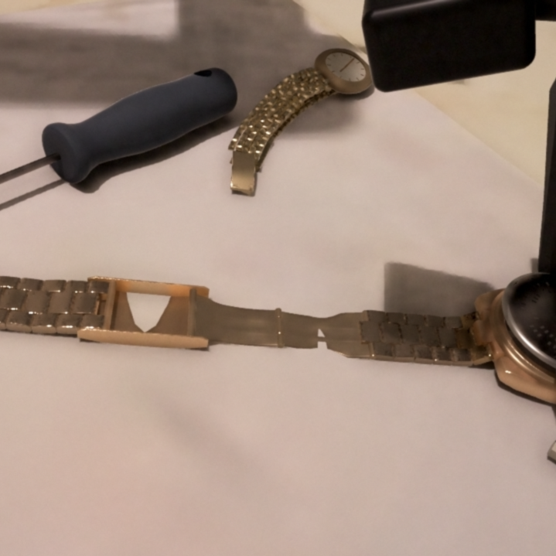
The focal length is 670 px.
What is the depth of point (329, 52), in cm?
37.8
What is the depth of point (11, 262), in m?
0.245
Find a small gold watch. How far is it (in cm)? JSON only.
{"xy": [250, 151], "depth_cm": 30.9}
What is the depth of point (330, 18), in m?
0.450
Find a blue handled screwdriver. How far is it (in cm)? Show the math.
Location: (118, 131)
Edges: (55, 122), (77, 182)
Apparent size = sqrt((77 - 55)^2 + (182 - 122)^2) = 64 px
Actual size ≈ 2.5 cm
Distance = focal length * actual size / apparent size = 670 * 2.5 / 64 = 26.2 cm
